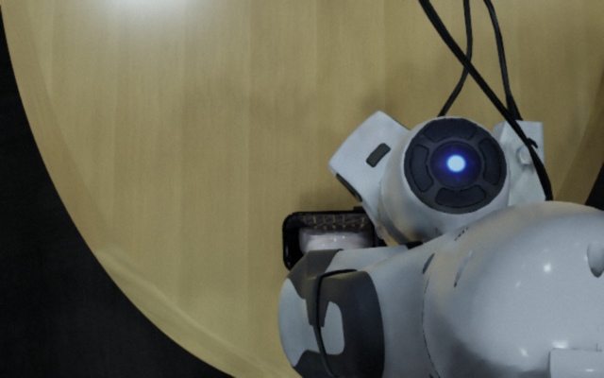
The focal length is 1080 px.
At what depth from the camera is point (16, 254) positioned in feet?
5.722

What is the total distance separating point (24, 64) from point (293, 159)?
32.6cm

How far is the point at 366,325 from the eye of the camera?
0.574 meters

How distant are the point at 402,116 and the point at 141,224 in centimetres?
31.2

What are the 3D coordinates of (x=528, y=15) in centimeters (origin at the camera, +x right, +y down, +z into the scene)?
(25.4, -19.5, 121.7)

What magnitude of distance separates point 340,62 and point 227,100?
133mm

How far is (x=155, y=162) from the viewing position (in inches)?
47.34

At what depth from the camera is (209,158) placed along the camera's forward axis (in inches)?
47.28

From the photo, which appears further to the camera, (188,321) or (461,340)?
(188,321)

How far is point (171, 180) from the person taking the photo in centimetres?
119.8

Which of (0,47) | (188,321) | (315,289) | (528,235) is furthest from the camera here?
(0,47)

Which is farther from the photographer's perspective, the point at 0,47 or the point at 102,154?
the point at 0,47

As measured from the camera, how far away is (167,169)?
1.200 meters

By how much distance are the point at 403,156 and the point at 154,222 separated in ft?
1.697

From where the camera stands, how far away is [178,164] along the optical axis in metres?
1.201

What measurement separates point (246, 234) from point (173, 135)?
14.0 cm

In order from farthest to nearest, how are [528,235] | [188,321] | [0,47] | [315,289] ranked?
[0,47] → [188,321] → [315,289] → [528,235]

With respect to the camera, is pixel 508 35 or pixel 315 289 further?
pixel 508 35

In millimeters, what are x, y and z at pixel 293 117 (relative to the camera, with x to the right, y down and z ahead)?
(-9, -79, 1206)

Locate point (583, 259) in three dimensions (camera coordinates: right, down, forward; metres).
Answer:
(0.109, 0.027, 0.420)

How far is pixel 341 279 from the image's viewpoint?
612mm

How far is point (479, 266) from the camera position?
44.6 cm

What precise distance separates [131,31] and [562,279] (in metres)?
0.891
